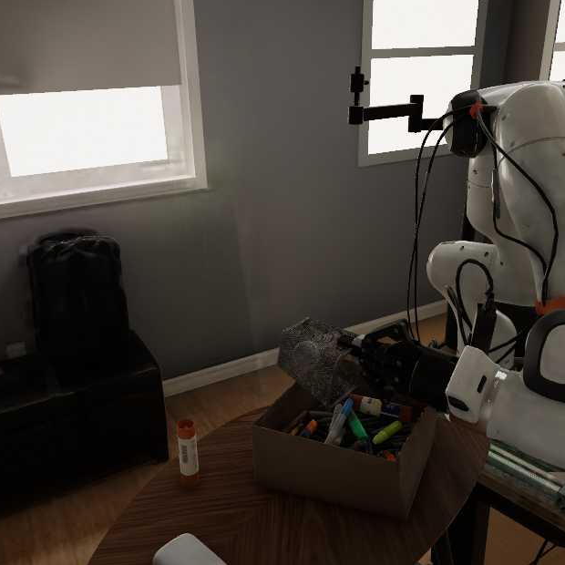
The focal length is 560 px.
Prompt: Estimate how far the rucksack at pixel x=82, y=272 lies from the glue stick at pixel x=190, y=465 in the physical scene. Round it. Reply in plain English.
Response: The real-world distance between the glue stick at pixel x=190, y=465 and the rucksack at pixel x=82, y=272 is approximately 1.4 m.

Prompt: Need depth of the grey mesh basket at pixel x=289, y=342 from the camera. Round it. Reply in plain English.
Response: Judging by eye, the grey mesh basket at pixel x=289, y=342 is 0.8 m from the camera.

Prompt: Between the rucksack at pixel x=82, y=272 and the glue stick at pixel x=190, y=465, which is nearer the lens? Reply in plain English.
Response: Comparing how far the glue stick at pixel x=190, y=465 and the rucksack at pixel x=82, y=272 are from the camera, the nearer is the glue stick.

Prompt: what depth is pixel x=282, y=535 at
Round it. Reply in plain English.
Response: Pixel x=282, y=535 lies at roughly 0.7 m from the camera.

